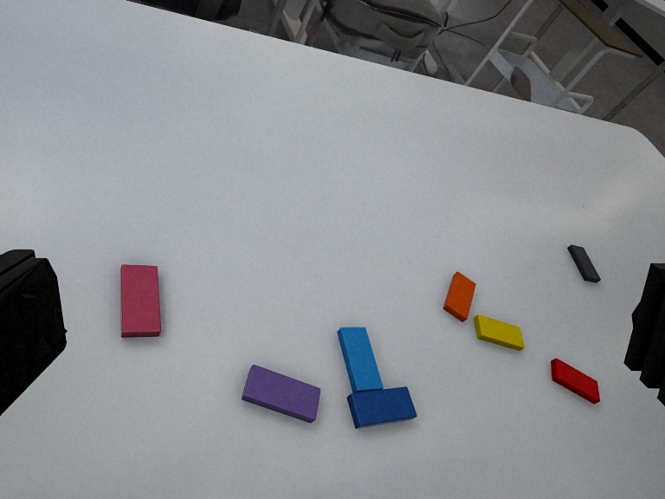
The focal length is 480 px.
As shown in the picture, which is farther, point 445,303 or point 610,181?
point 610,181

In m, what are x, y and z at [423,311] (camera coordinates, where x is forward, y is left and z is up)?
(0.367, -0.070, -0.047)

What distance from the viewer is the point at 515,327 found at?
392 mm

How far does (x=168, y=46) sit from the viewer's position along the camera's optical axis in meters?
0.422

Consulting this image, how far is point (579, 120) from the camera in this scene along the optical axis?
0.793 m

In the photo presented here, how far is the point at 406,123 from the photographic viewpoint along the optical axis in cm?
52.9

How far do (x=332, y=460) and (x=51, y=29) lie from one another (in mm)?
374

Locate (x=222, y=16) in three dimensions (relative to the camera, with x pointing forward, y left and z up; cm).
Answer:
(116.0, 26.7, 56.2)

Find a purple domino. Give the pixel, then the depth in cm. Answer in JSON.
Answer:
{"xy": [286, 393], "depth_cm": 26.9}

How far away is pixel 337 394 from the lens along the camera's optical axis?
11.46 inches

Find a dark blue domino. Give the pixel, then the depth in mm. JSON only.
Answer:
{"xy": [398, 402], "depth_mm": 298}

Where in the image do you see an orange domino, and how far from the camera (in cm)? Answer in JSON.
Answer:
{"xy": [456, 299], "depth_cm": 38.0}

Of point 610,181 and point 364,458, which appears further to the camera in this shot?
point 610,181

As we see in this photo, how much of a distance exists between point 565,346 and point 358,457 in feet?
0.789

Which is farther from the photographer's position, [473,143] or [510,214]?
[473,143]

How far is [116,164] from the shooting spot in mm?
320

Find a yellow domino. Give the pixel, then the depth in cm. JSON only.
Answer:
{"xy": [504, 337], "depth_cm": 37.9}

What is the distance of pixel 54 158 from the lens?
302 mm

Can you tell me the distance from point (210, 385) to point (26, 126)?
0.671 ft

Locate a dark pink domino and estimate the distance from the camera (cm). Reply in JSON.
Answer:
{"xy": [135, 280], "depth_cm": 26.9}

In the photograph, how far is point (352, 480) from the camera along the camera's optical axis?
0.264m

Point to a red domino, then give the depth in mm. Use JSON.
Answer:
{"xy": [565, 379], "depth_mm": 381}

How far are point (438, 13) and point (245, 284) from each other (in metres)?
1.314
